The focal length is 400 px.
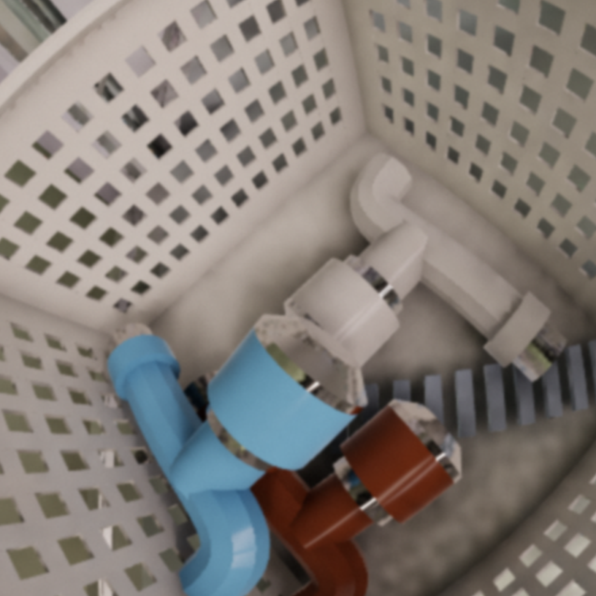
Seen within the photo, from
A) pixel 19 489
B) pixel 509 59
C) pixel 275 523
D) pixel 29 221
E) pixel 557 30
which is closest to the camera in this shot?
pixel 19 489

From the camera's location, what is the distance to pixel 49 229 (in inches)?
5.13

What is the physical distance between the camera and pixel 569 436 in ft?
0.444

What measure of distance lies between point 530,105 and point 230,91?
171 mm

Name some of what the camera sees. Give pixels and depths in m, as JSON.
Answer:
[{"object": "blue tap", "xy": [311, 403], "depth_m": 0.093}, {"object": "brown tap", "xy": [378, 454], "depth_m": 0.119}, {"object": "white tap", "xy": [362, 289], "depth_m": 0.137}]

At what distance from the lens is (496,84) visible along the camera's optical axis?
0.197 metres

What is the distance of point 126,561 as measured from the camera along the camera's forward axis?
0.091m

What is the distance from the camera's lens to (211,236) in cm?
18.4

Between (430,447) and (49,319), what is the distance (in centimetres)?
15.4

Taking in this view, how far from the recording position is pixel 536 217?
0.144 metres

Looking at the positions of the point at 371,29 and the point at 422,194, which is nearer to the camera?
the point at 371,29

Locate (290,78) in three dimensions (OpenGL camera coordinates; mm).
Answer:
(-1, 93, -154)

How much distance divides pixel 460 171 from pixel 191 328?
0.145 metres

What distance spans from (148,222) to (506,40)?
25.1cm

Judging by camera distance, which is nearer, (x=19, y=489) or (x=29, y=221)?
(x=19, y=489)

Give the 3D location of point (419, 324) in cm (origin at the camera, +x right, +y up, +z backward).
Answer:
(5.1, -1.1, -16.6)

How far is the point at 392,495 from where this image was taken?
0.113m

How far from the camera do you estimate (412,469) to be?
0.114 meters
